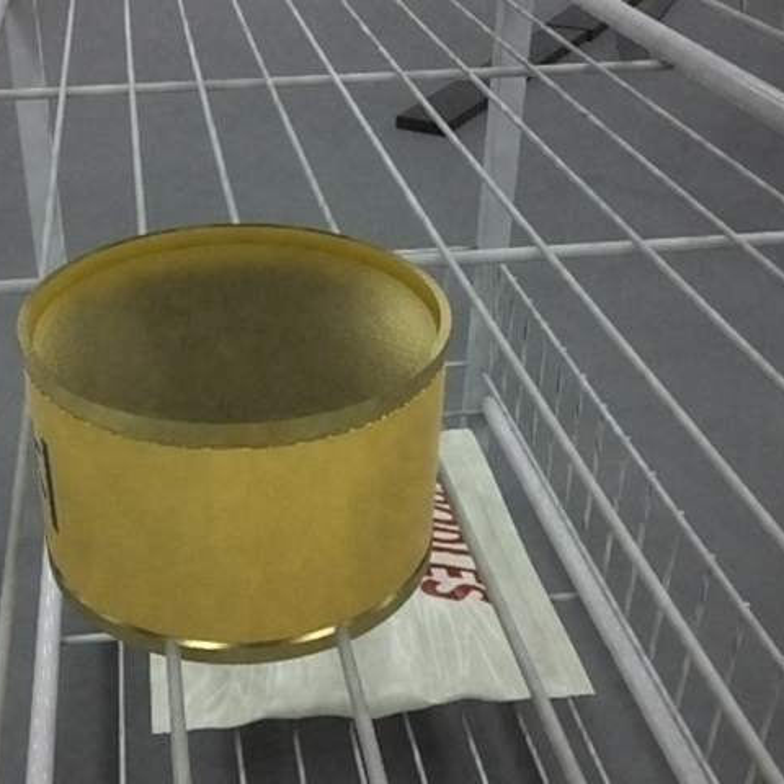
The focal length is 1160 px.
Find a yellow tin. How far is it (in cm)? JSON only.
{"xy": [265, 523], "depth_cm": 14.9}
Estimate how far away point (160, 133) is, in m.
1.341
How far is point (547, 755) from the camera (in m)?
0.554
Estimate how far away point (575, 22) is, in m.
1.667
